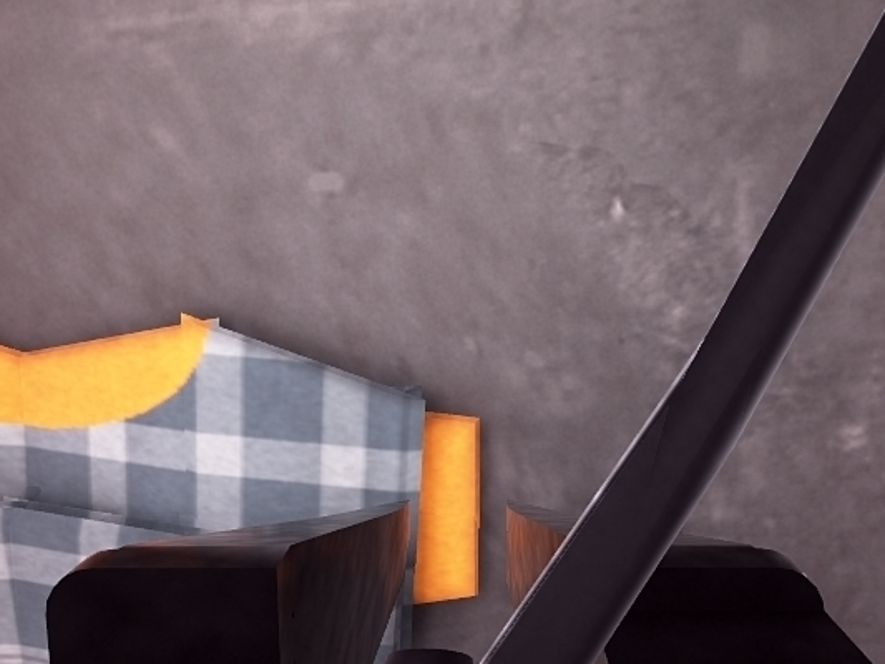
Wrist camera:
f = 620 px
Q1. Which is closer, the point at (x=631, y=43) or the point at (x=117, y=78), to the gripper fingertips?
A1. point at (x=631, y=43)

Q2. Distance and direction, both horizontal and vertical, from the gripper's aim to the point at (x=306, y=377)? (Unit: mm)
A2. left 48 and up 27

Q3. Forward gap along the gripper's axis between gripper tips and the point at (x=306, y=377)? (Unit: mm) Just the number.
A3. 37

